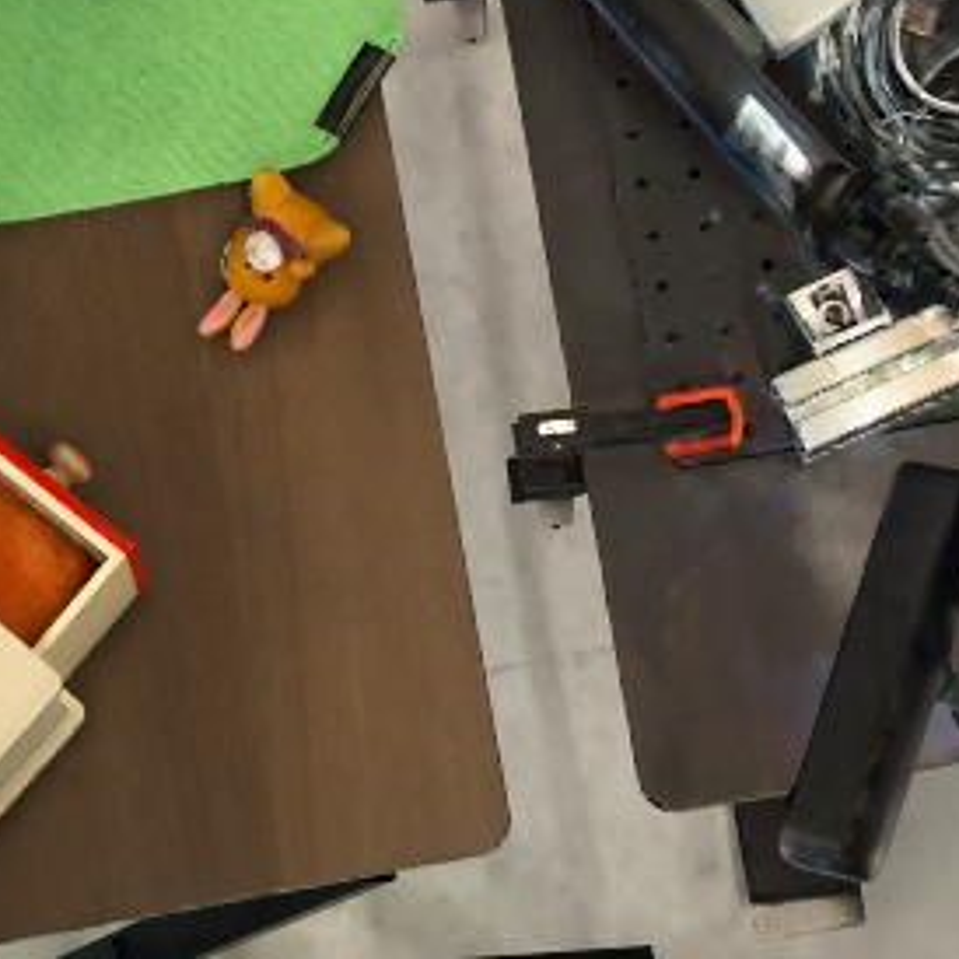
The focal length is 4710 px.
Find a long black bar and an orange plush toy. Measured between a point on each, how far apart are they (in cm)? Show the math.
Long black bar: pixel (659, 22), depth ~ 220.8 cm
Orange plush toy: pixel (274, 229), depth ~ 223.2 cm
Offset across the image ~ 20.6 cm
Depth offset = 223.2 - 220.8 = 2.4 cm
Distance = sqrt(offset across the image**2 + depth offset**2) = sqrt(20.6**2 + 2.4**2) = 20.7 cm
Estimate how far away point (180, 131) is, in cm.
226.8
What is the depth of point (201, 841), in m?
2.197
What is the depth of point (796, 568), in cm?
221.6
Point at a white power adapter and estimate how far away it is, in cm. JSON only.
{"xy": [778, 5], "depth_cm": 224.2}
